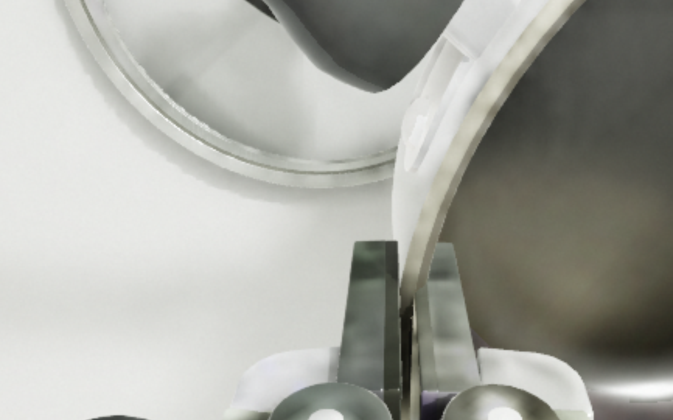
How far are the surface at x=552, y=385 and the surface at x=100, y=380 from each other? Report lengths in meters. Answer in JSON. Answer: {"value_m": 0.241}
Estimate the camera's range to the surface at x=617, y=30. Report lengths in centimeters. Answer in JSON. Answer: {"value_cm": 13.3}
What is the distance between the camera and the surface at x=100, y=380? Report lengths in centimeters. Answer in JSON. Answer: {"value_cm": 26.8}
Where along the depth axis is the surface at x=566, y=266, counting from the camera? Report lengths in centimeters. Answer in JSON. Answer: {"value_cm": 15.7}
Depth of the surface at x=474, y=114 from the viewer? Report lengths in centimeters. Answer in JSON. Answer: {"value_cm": 7.1}
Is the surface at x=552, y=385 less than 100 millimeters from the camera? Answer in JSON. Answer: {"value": true}
